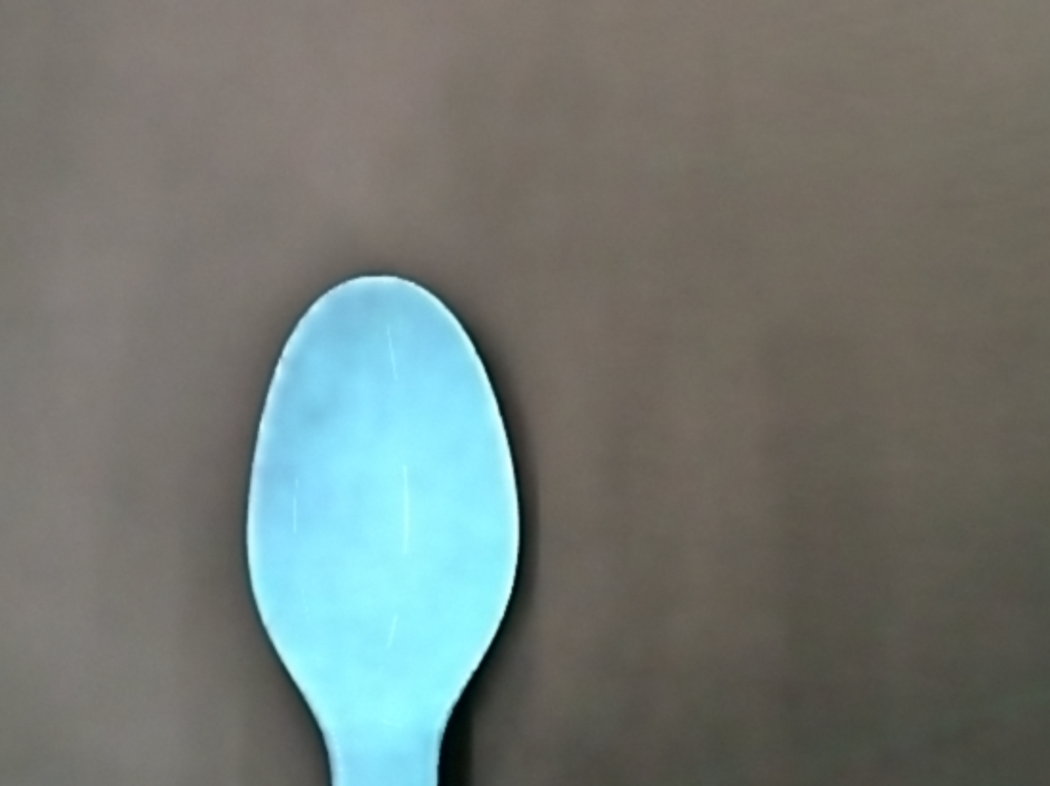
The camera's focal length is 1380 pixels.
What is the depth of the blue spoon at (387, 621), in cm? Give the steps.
Real span ≈ 2.9 cm
Edges: (262, 621), (499, 621)
Span in the image = 499 − 262 = 237 px
Depth = focal length × real span ÷ span in the image = 1380 × 2.9 ÷ 237 = 16.9 cm
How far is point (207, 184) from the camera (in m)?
0.193
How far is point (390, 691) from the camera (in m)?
0.165
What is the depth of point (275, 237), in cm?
19.1
